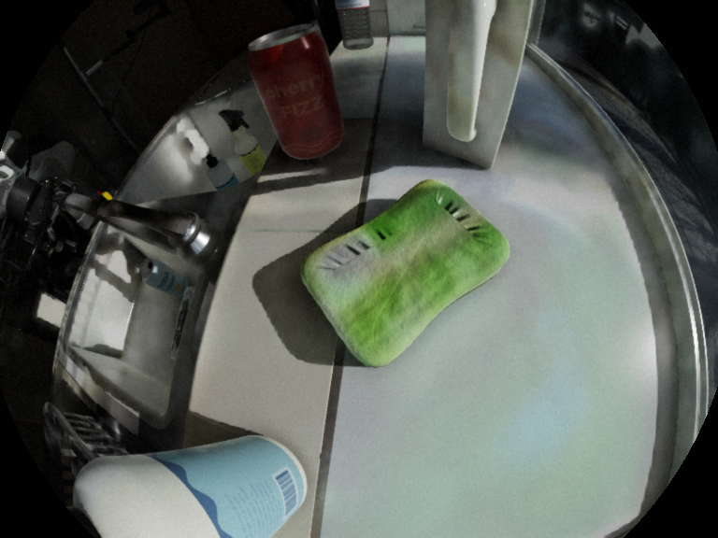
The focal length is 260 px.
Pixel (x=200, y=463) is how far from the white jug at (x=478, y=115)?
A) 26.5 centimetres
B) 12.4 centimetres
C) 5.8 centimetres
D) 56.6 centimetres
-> A) 26.5 centimetres
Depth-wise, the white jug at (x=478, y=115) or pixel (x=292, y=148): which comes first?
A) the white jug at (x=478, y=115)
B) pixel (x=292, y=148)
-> A) the white jug at (x=478, y=115)
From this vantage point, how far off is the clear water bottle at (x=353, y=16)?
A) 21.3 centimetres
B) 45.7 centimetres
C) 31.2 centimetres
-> C) 31.2 centimetres
